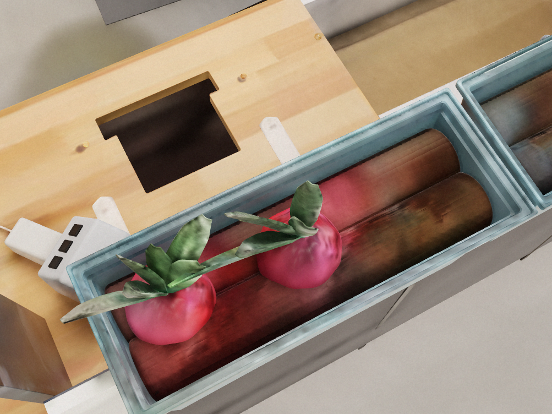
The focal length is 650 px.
Q: What distance is the toy radish at 180,315 from the camera at in m?
A: ~0.362 m
Q: I'd like the distance from the camera to pixel 327,26. Use m.
A: ~0.720 m
Q: As seen in the photo, which lies farther from the camera: pixel 123,372 or pixel 364,330?
A: pixel 364,330
Q: How far is pixel 202,15 from me, looking through this camera in m?
A: ~1.339 m
Q: i need the depth for pixel 200,334
Use m.
A: ~0.373 m
Q: How far away does pixel 57,342 sit from the point where this was shot in m?
A: ~0.521 m
